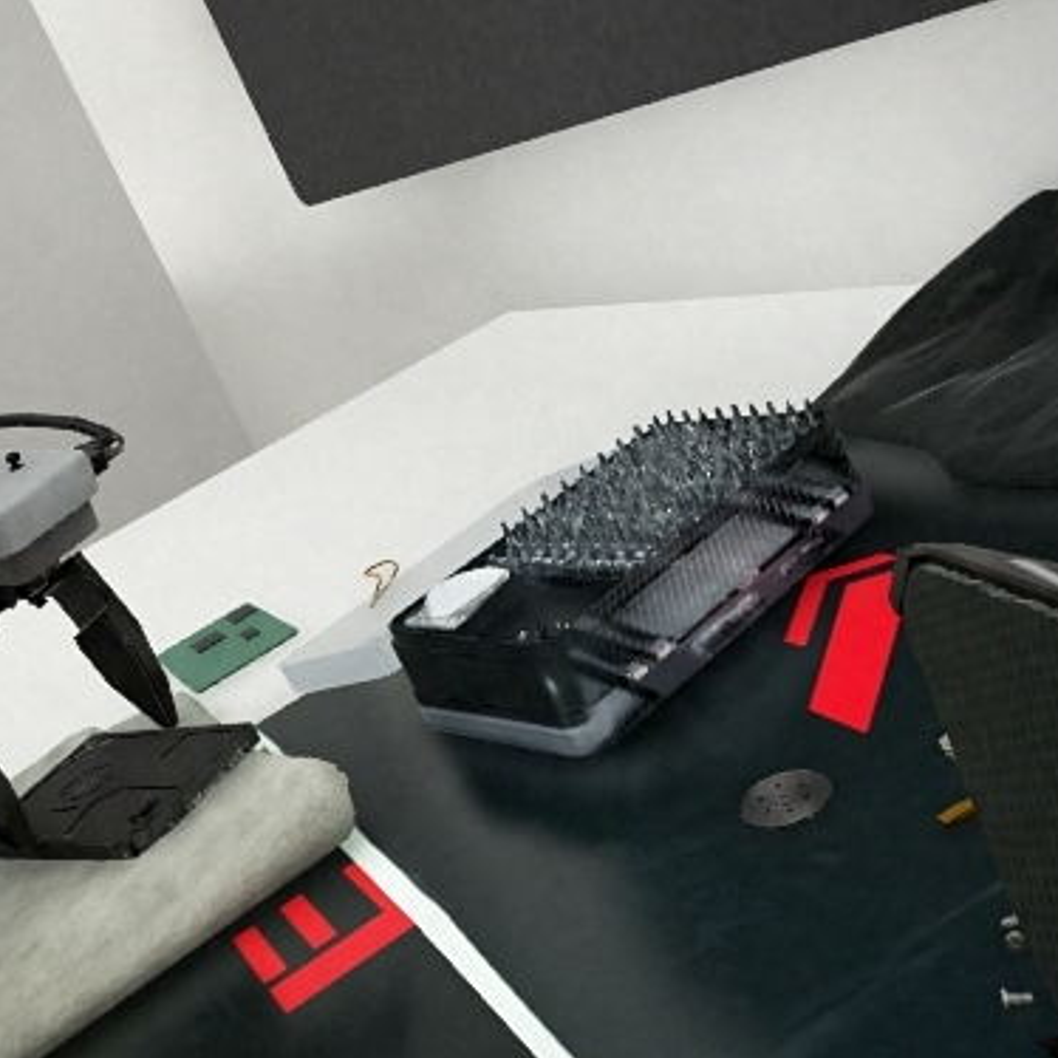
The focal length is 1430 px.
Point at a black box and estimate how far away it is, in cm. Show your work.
Position in the image: (804, 502)
Edge pixels: (424, 718), (834, 422)
Size in pixels = sqrt((834 - 424)**2 + (718 - 422)**2) = 506 px
Real size ~ 16.9 cm
Distance from the camera = focal length * real size / size in pixels = 1430 * 16.9 / 506 = 47.8 cm
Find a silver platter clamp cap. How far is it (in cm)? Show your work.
Position in the image: (751, 801)
Edge pixels: (743, 820), (827, 778)
Size in pixels = sqrt((827 - 743)**2 + (820 - 778)**2) = 94 px
Real size ~ 2.4 cm
Distance from the camera = focal length * real size / size in pixels = 1430 * 2.4 / 94 = 36.5 cm
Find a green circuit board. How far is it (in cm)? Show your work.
Position in the image: (258, 632)
Edge pixels: (175, 675), (274, 616)
Size in pixels = sqrt((274 - 175)**2 + (675 - 616)**2) = 115 px
Real size ~ 5.3 cm
Distance from the camera = focal length * real size / size in pixels = 1430 * 5.3 / 115 = 65.9 cm
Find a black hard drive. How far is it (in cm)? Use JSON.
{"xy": [74, 810], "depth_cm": 52.3}
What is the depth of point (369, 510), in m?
0.779
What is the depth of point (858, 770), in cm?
35.8
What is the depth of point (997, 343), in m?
0.554
